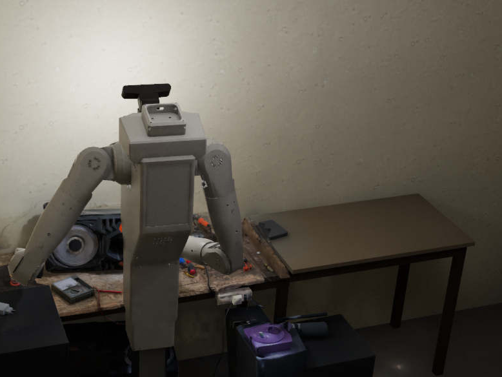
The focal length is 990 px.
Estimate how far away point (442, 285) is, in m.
5.476
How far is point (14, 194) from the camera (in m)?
4.338
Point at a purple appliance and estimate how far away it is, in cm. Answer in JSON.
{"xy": [266, 339], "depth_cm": 416.0}
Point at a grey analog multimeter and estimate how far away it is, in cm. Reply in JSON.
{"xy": [78, 289], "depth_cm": 414.6}
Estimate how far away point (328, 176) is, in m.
4.872
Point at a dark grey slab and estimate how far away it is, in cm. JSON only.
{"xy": [273, 231], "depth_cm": 464.3}
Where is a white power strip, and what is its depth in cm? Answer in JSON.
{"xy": [230, 295], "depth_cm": 427.9}
